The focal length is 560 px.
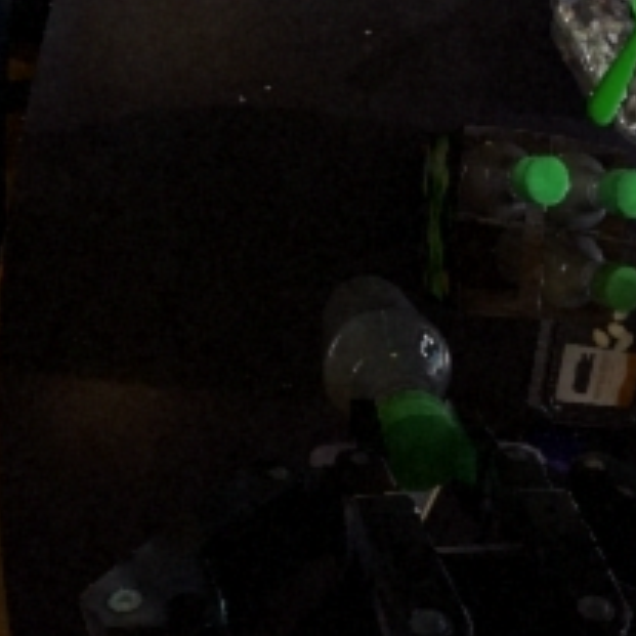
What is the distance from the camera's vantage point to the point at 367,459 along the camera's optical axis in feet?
0.398

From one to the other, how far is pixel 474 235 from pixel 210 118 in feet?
0.725

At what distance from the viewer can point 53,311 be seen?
1.425 feet

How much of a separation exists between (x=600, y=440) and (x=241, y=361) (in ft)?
1.104

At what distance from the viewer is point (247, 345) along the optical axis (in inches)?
17.50

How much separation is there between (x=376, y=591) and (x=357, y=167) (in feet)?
1.232

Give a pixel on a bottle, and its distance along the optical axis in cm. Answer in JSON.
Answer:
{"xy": [413, 351], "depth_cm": 19.6}

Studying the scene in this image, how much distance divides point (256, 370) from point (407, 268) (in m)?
0.145

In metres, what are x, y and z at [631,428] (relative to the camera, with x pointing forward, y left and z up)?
(0.467, -0.299, -0.095)

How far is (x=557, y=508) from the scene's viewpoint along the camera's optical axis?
93 millimetres

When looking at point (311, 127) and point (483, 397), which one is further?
point (483, 397)

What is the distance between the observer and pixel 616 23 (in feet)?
1.177

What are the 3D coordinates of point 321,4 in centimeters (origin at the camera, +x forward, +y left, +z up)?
(38.7, -0.2, 24.3)

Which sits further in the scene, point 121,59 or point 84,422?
point 84,422

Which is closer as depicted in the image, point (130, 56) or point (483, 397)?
point (130, 56)

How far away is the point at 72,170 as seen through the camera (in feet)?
1.345

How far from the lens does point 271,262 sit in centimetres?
43.1

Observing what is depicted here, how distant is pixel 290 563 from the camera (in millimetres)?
118
